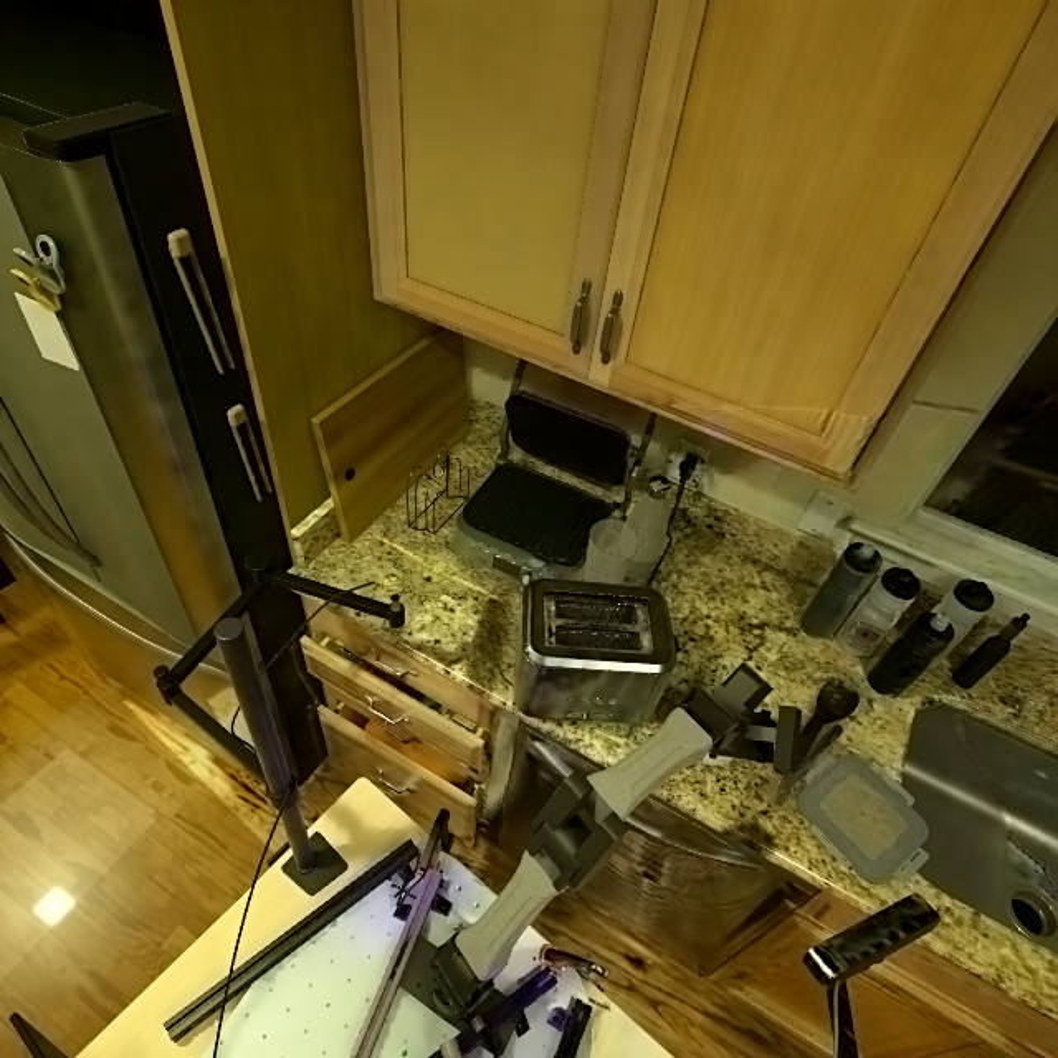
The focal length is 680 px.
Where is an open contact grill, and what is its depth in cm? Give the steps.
Pixel: (544, 519)
Edge pixels: (515, 581), (583, 411)
Span in the image = √((583 - 515)² + (581 - 411)²) = 183 px
Actual span ≈ 37.7 cm
Distance = focal length × actual span / span in the image = 680 × 37.7 / 183 = 140.1 cm
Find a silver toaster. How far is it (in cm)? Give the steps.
Pixel: (577, 658)
Edge pixels: (515, 646), (675, 656)
Span in the image = √((675 - 515)² + (656 - 646)²) = 160 px
Actual span ≈ 27.1 cm
Distance = focal length × actual span / span in the image = 680 × 27.1 / 160 = 115.2 cm
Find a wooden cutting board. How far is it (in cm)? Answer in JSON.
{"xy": [404, 430], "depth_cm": 152.7}
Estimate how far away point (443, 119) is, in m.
0.991
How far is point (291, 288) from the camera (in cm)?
109.9
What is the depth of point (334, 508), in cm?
144.0
